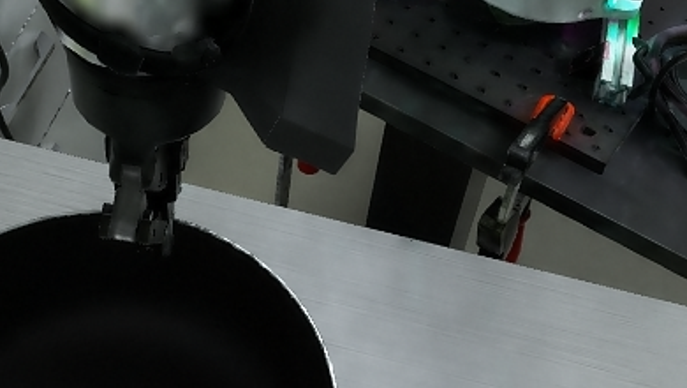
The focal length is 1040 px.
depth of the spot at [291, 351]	599 millimetres
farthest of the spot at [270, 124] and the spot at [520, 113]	The spot at [520, 113]
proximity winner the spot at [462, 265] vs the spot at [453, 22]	The spot at [462, 265]
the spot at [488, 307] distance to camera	741 millimetres
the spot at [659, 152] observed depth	836 millimetres
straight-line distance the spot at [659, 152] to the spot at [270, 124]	491 millimetres
